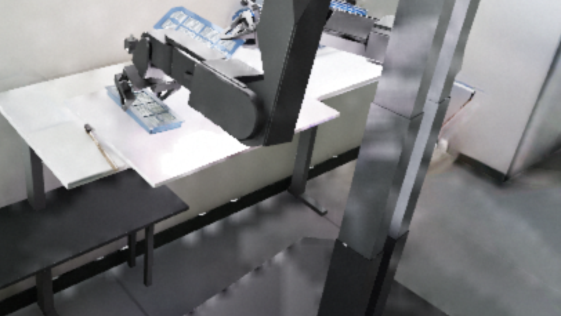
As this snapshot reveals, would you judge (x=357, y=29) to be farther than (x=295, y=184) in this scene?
No

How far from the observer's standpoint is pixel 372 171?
1104 millimetres

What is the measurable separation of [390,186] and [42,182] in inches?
33.21

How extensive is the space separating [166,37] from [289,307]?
2.586ft

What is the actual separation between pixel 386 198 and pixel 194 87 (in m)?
0.404

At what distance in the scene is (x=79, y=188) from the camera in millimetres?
1532

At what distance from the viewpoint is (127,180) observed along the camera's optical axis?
5.236ft

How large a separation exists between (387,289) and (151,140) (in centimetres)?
61.5

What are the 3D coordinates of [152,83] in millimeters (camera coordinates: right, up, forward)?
(-259, 152, 1164)

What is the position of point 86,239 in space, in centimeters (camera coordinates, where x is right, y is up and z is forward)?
(-46.8, -20.0, 137.8)

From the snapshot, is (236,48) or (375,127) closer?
(375,127)

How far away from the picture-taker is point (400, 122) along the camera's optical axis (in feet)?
3.376

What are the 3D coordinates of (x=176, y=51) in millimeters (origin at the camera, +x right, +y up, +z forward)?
(-187, 193, 1036)

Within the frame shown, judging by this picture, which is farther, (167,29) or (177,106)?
(177,106)

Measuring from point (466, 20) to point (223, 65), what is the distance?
403mm

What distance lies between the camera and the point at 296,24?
0.827 m

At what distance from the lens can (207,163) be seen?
3.720 feet

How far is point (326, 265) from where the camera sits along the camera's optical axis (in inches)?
65.68

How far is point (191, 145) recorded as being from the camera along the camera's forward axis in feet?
3.863

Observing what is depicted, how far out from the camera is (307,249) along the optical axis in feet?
5.615

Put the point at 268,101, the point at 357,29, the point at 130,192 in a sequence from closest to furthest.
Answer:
the point at 268,101, the point at 357,29, the point at 130,192

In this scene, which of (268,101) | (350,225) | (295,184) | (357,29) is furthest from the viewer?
(295,184)

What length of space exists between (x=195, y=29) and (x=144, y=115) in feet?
0.859
